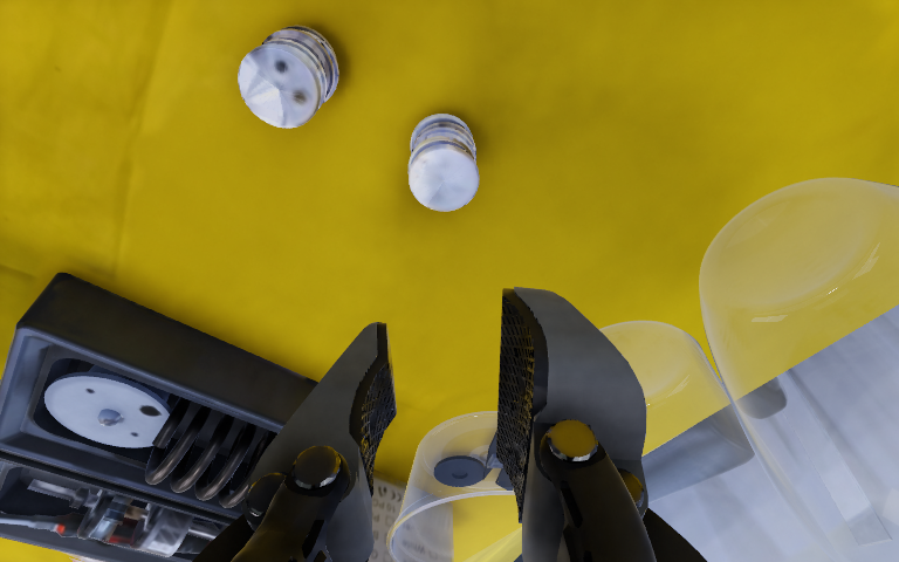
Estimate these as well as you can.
The forward offset of the dark coil spring at (234,458) from the gripper's fingertips along the tool axis is 0.058 m.
Horizontally, the silvery disc at (289,81) is offset from the gripper to the left.
From the fingertips, the distance to the motor rotor at (153,520) comes to 0.332 m.
With respect to the gripper tips, the lateral displacement of the dark coil spring at (234,458) is 0.123 m left.
